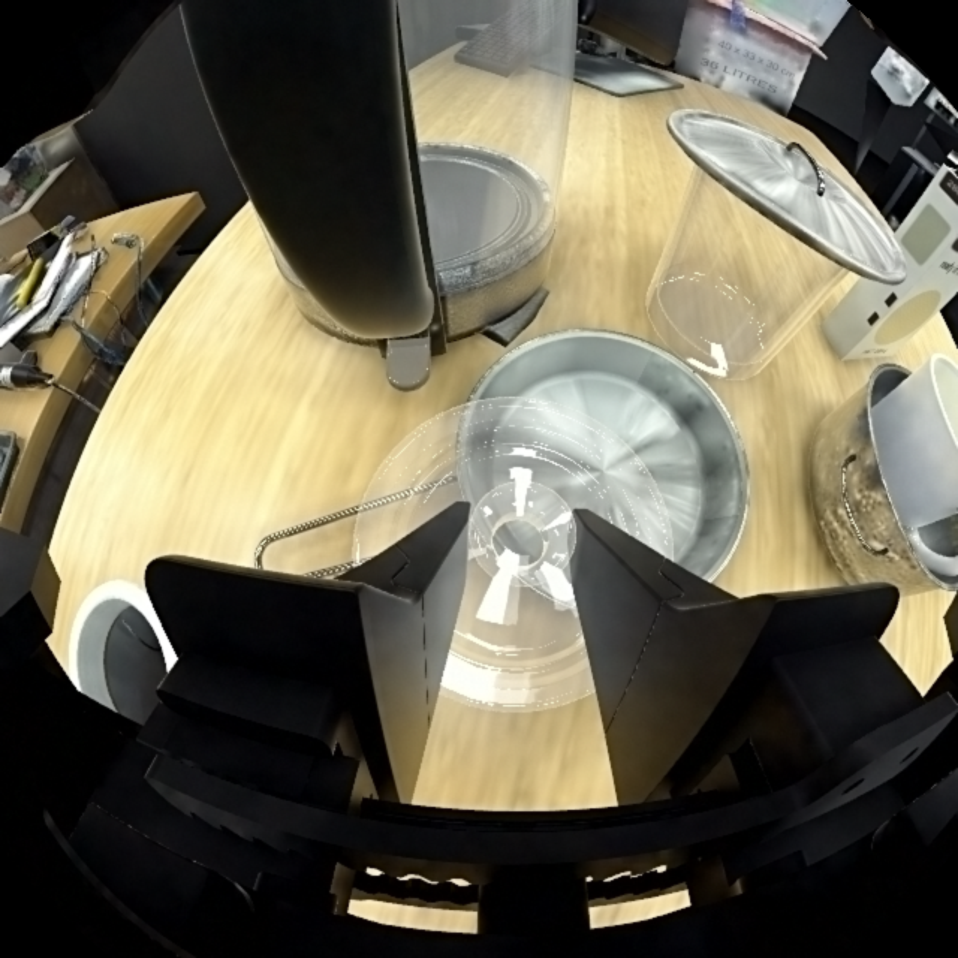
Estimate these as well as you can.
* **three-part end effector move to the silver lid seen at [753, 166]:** 8.8 centimetres right, 12.0 centimetres up and 4.0 centimetres forward
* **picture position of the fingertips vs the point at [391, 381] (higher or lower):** lower
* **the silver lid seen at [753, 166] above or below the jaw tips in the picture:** above
